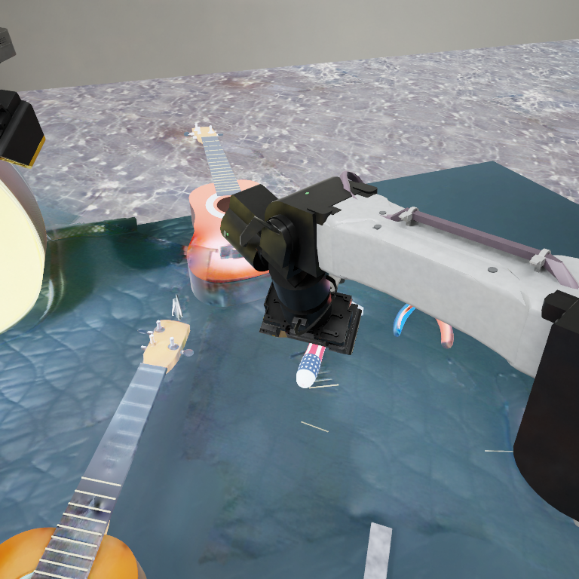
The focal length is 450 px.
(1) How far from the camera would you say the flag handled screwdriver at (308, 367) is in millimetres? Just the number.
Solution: 628
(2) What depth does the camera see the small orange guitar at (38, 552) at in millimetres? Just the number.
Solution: 425
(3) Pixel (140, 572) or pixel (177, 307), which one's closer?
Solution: pixel (140, 572)
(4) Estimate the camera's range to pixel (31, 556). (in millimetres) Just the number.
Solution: 422
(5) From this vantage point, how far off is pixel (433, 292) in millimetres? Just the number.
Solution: 293
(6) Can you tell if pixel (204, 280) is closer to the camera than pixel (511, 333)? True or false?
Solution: False.
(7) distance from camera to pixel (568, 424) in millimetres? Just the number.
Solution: 231
